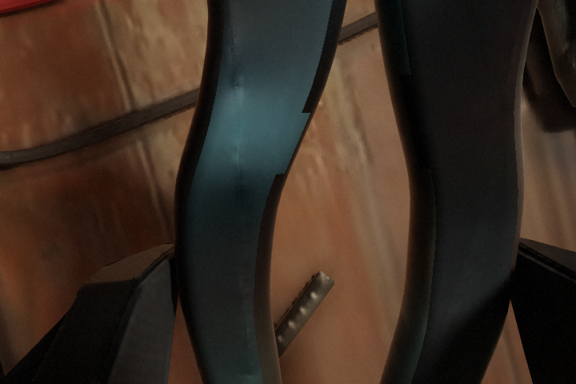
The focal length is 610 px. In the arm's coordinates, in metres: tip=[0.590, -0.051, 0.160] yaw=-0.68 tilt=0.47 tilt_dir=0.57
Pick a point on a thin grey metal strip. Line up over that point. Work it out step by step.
Thin grey metal strip: at (302, 314)
Going straight down, the gripper lands at: (283, 217)
Offset right in the image ≈ 0.004 m
Offset up in the image ≈ -0.027 m
Image right, in the arm's axes = (cos(yaw), sin(yaw)) = (cos(-0.68), sin(-0.68)) = (0.778, -0.629)
Image up, in the arm's axes = (-sin(yaw), cos(yaw)) = (0.629, 0.778)
Move = offset right × image right + offset up × image up = 0.004 × (0.778, -0.629) + (-0.027) × (0.629, 0.778) = (-0.014, -0.024) m
Target = tip + move = (0.590, -0.051) + (-0.014, -0.024) = (0.576, -0.075) m
Length of the move = √((-0.014)² + (-0.024)²) = 0.028 m
Lined up before moving (within 0.02 m)? 0.028 ≥ 0.02, so no
